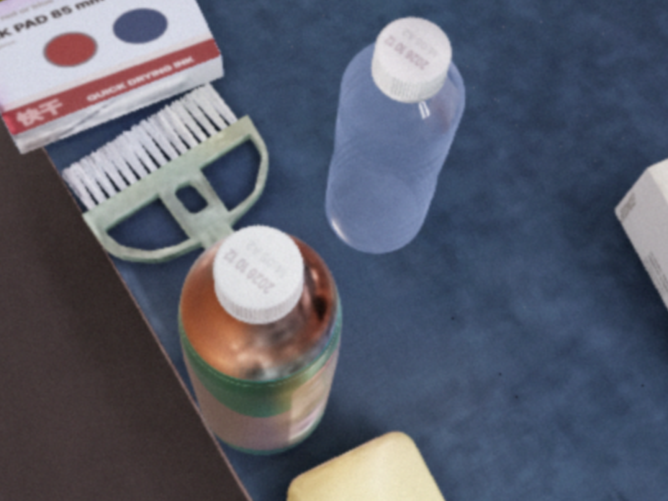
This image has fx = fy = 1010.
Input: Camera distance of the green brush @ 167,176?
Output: Roughly 56.5 cm.
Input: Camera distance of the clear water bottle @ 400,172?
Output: Roughly 45.8 cm.
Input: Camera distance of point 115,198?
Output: Roughly 55.8 cm.
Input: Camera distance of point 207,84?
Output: Roughly 58.7 cm.
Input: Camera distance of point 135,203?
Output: Roughly 55.8 cm.
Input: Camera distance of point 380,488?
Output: Roughly 48.8 cm.
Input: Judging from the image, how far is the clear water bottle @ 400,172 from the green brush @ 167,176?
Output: roughly 16.3 cm
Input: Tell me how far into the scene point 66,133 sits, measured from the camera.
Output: Estimated at 57.4 cm.
